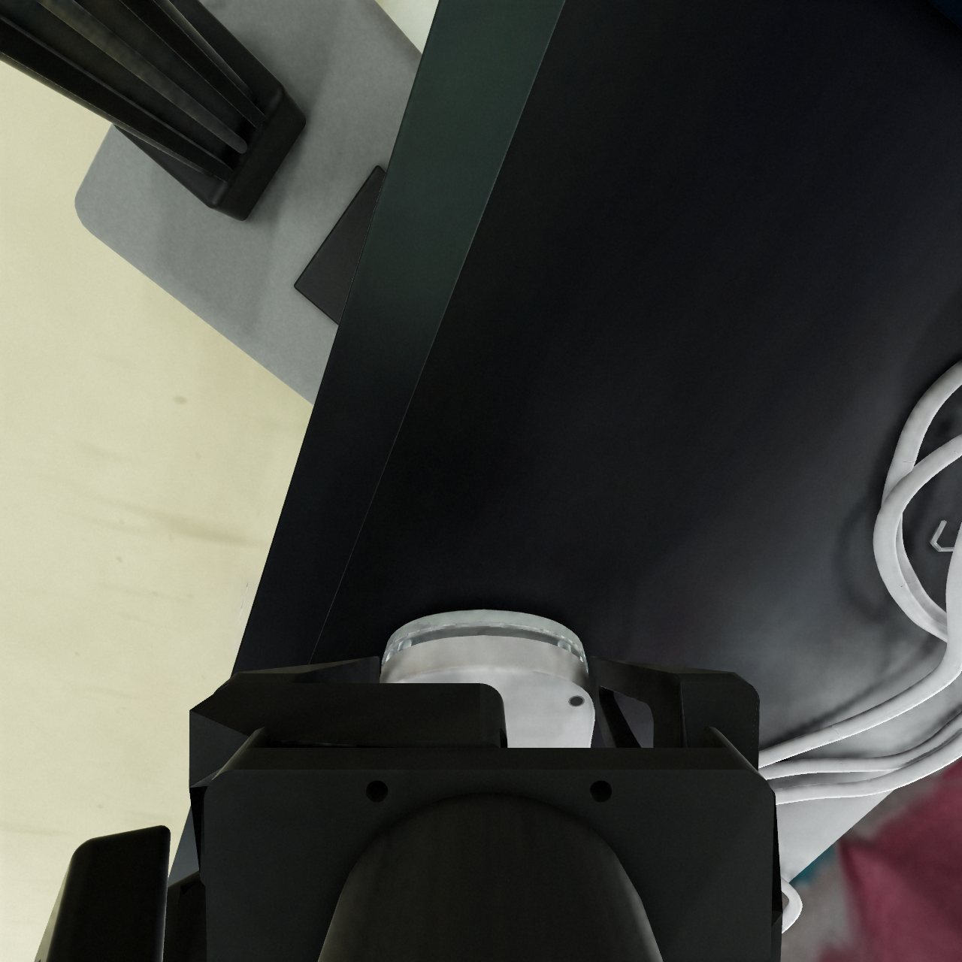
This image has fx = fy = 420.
Question: How far must I push the gripper forward so the fingertips line up with the white power cable @ <912, 768>?
Answer: 5.5 cm ahead.

Question: Right or left: which way to slide the gripper toward the white power cable @ <912, 768>?
Answer: Right for the white power cable @ <912, 768>.

Question: In the robot's wrist image, does the tool tip move up or down to aim at the white power cable @ <912, 768>?
Answer: Down, as the camera sees it.

